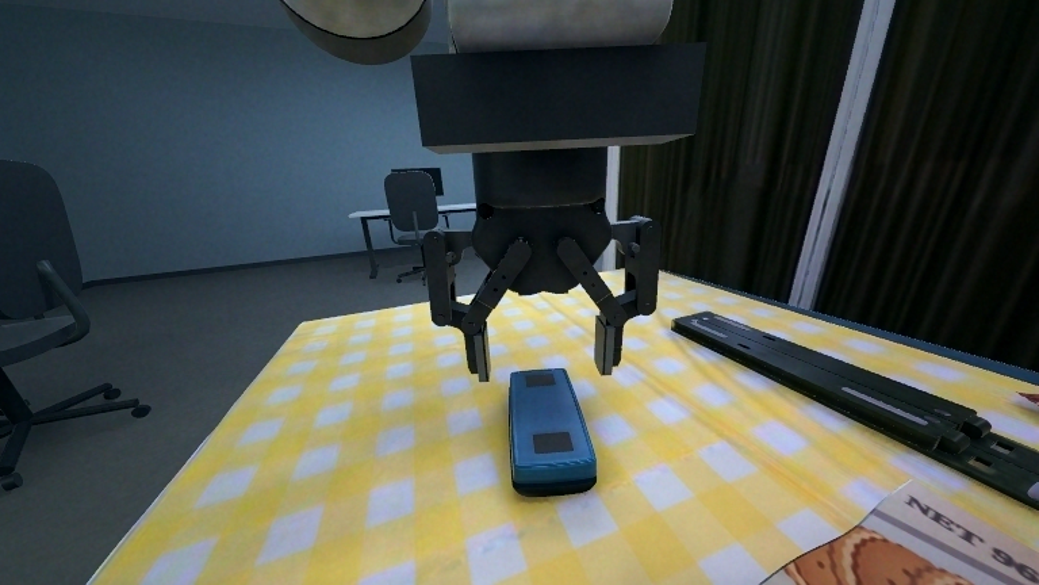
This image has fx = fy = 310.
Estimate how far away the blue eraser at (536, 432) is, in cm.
22.7
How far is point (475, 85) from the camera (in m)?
0.096
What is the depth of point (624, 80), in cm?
9.6
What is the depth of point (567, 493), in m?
0.193
